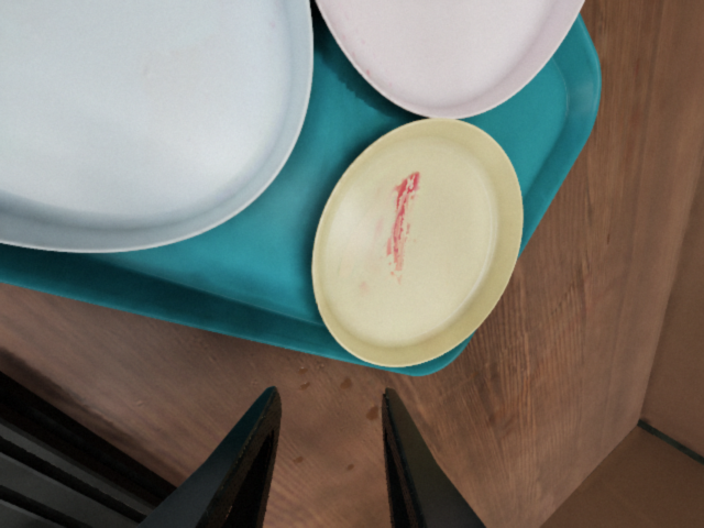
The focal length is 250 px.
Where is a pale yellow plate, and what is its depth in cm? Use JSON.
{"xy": [438, 272], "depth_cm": 21.2}
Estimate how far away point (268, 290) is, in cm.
16.8
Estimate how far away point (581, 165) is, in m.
0.258
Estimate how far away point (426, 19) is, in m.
0.146
